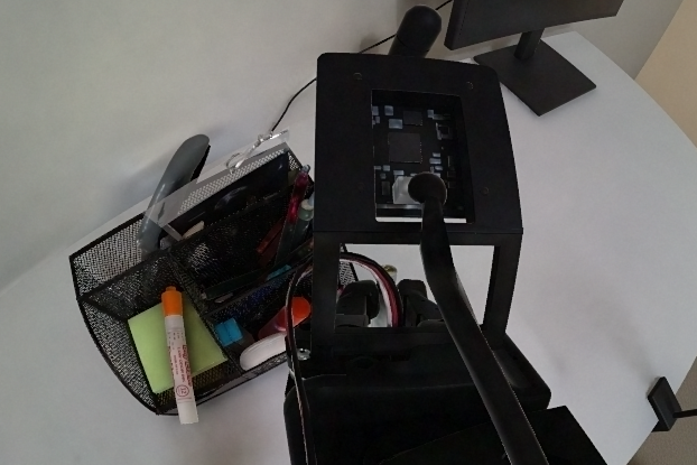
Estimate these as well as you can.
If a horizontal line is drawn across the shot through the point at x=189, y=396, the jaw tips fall above it.
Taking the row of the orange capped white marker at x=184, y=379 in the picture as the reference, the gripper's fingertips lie above it.
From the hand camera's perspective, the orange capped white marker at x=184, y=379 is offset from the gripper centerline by 106 mm down.
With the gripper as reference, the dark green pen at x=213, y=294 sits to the left.
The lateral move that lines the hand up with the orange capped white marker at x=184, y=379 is 136 mm left.
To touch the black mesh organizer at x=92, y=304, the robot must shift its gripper 218 mm left, 48 mm down and 69 mm forward.
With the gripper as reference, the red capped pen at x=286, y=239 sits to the left.
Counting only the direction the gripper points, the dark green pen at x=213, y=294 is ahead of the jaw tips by 114 mm.
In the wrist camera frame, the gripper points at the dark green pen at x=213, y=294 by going down.
